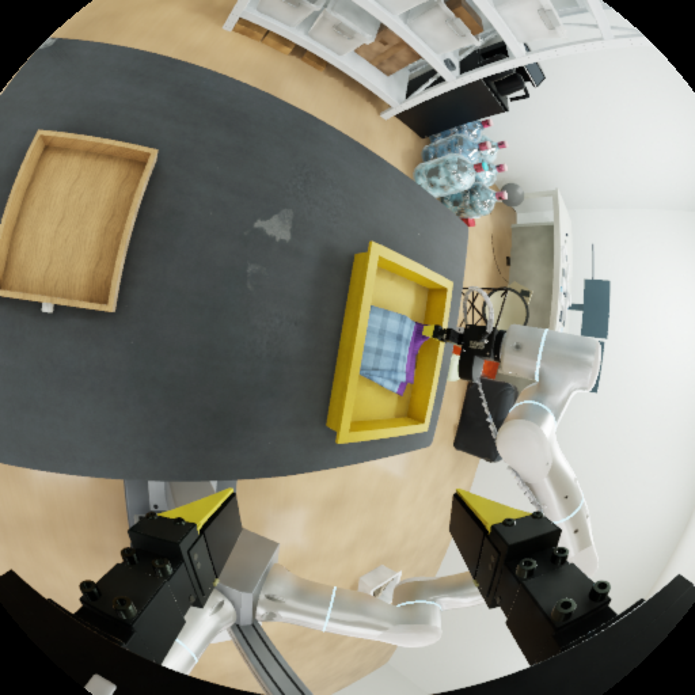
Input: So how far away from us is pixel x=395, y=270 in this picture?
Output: Roughly 62.5cm.
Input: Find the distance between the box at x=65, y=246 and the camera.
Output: Roughly 26.1cm.
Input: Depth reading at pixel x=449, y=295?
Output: Roughly 69.8cm.
